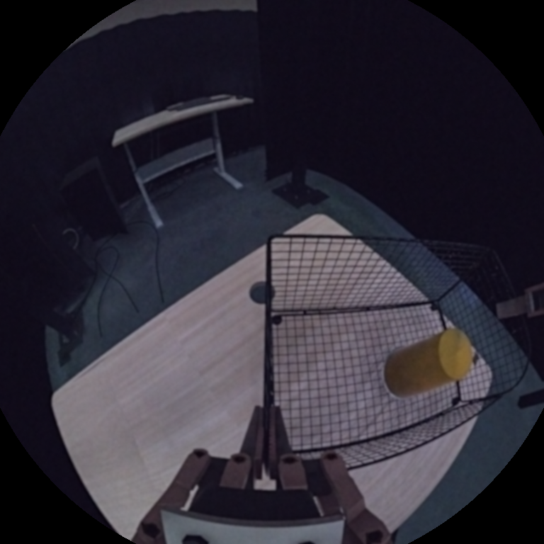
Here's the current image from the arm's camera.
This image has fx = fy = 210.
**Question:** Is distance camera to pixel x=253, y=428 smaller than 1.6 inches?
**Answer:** No.

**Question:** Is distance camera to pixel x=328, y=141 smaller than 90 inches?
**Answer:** Yes.

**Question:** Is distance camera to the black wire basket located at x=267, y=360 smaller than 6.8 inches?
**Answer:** Yes.

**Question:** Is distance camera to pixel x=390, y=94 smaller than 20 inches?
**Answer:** No.

